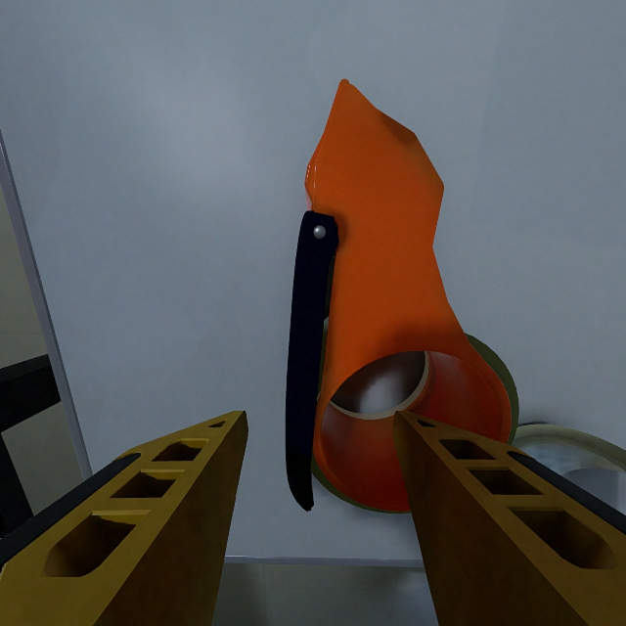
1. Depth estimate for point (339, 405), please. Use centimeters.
about 14.6 cm
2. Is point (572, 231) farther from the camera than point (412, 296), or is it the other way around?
point (572, 231)
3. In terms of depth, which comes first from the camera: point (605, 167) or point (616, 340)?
point (605, 167)
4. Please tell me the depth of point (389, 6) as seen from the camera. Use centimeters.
about 9.8 cm
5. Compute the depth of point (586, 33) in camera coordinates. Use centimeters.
about 10.0 cm
